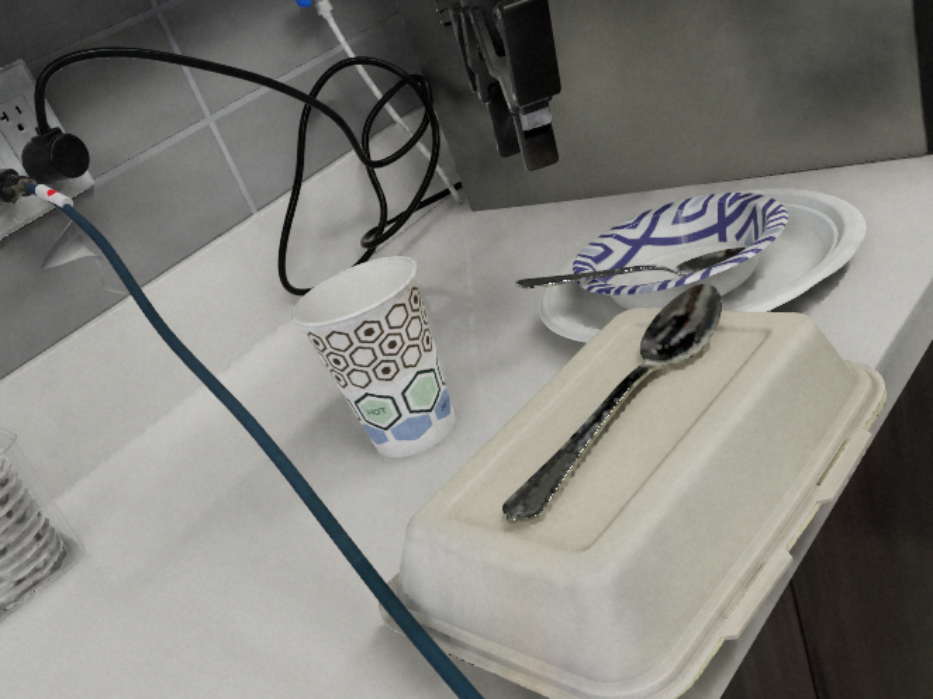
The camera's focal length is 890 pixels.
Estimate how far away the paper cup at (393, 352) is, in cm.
61.5
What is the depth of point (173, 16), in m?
0.837
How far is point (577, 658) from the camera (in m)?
0.343
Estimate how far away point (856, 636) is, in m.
0.574
